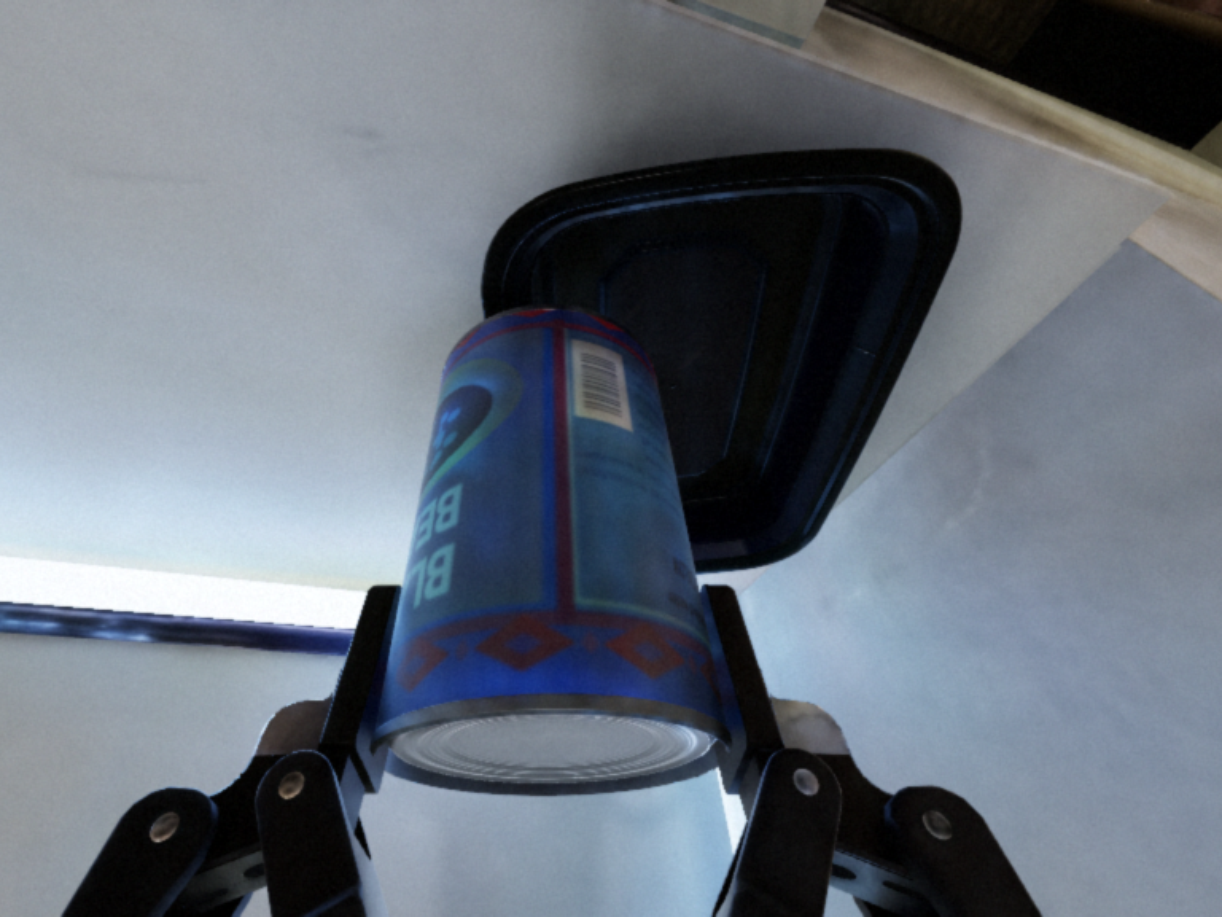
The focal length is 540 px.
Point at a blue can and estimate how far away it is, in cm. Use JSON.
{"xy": [581, 690], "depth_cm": 8.7}
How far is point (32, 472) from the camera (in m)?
0.292
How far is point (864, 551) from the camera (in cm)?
31.4
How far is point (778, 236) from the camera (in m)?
0.205
